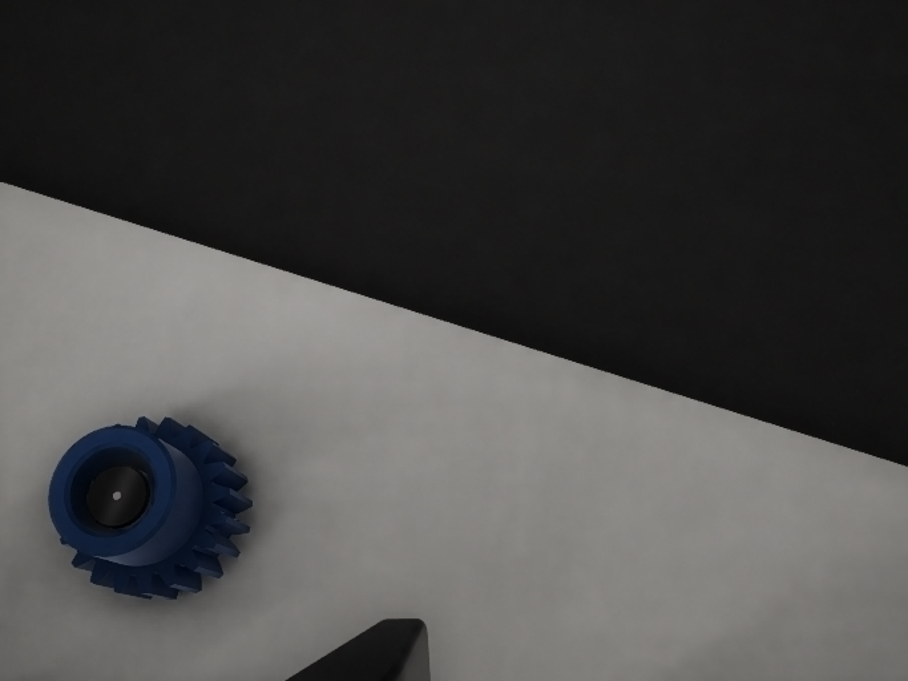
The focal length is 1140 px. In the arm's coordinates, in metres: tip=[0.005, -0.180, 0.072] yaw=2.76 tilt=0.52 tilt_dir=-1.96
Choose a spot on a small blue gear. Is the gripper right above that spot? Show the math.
Small blue gear: pixel (194, 484)
Where the gripper would land: (668, 677)
Offset right in the picture ~ -0.059 m
Offset up in the picture ~ 0.023 m
Picture right, in the arm's axes = (cos(yaw), sin(yaw)) = (cos(2.76), sin(2.76)) = (-0.928, 0.372)
Picture up, in the arm's axes = (-sin(yaw), cos(yaw)) = (-0.372, -0.928)
Move = offset right * picture right + offset up * picture up = -0.059 * (-0.928, 0.372) + 0.023 * (-0.372, -0.928) = (0.046, -0.043) m
Goal = tip + move = (0.005, -0.180) + (0.046, -0.043) = (0.051, -0.223) m
Length of the move = sqrt(0.046**2 + (-0.043)**2) = 0.063 m
Lined up (within 0.02 m)? 0.063 >= 0.02, so no
